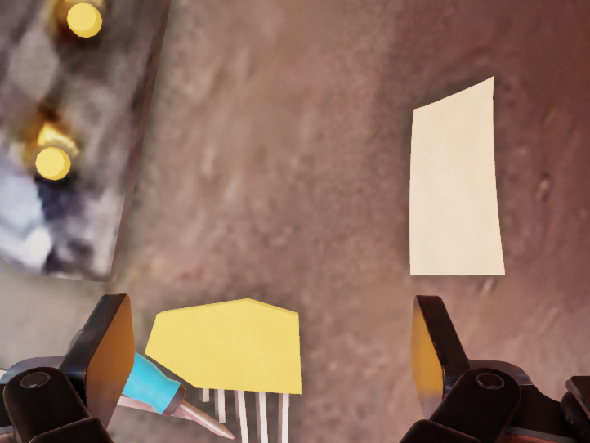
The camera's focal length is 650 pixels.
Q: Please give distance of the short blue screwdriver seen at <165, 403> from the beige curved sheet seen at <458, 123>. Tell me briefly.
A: 196 mm
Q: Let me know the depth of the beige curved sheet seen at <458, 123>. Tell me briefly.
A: Looks like 319 mm.
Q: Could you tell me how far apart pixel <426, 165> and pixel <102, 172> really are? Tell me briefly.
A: That's roughly 156 mm.
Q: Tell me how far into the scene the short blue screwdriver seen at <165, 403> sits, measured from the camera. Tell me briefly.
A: It's roughly 311 mm from the lens.
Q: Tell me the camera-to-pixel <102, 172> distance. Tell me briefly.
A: It's roughly 307 mm from the lens.
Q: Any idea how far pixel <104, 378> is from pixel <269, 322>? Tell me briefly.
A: 168 mm or so.
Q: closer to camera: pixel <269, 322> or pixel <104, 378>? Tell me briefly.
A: Going with pixel <104, 378>.
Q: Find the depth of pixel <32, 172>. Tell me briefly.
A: Around 306 mm.
